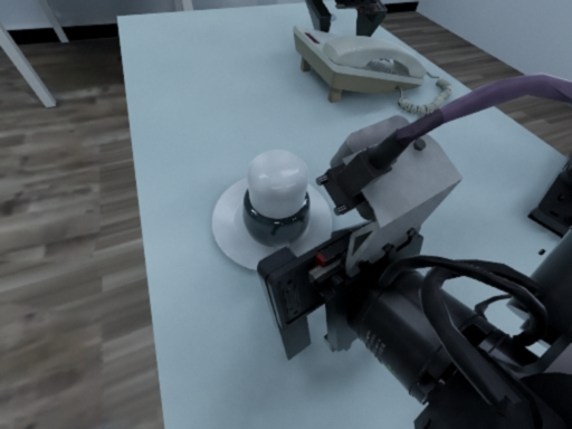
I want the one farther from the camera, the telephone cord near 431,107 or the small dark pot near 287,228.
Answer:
The telephone cord.
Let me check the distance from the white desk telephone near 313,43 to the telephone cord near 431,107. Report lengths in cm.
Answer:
Approx. 22.3 cm.
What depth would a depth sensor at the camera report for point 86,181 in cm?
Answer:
Approx. 127.9 cm.
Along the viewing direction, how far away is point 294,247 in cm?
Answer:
Approx. 28.6 cm.
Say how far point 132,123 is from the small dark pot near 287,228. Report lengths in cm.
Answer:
Approx. 30.9 cm.
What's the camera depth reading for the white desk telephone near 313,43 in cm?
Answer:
Approx. 42.7 cm.
